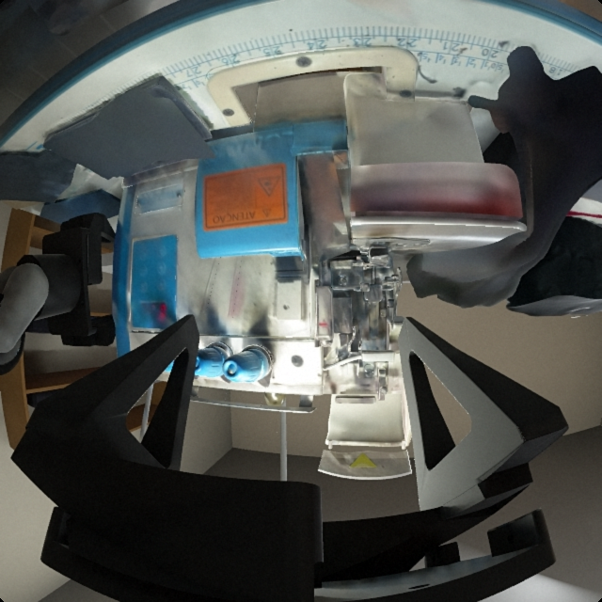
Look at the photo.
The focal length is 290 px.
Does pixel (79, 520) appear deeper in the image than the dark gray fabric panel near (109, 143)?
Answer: No.
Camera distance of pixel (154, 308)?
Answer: 8.8 inches.
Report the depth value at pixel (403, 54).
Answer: 4.5 inches.
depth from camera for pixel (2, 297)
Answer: 5.0 inches.
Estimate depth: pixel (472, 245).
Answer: 6.7 inches.
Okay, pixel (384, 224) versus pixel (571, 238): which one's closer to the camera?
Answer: Pixel (384, 224).
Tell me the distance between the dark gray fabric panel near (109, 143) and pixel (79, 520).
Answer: 9.4 inches.
